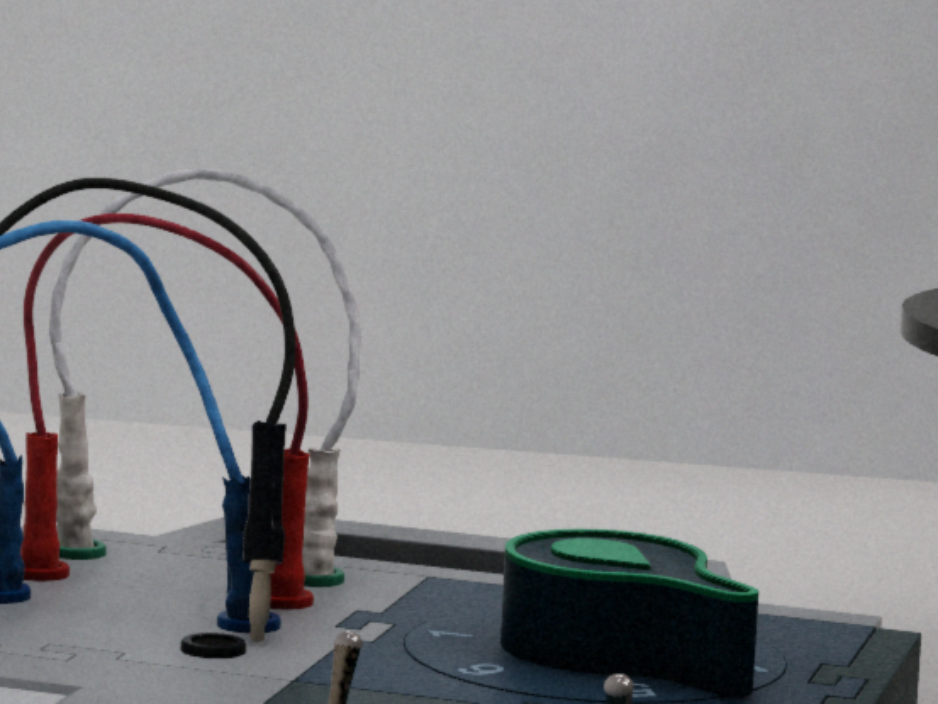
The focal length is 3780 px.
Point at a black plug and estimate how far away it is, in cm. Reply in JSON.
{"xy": [265, 516], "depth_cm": 78.1}
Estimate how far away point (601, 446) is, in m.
1.401
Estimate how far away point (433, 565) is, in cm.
88.0
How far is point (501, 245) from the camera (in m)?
1.404
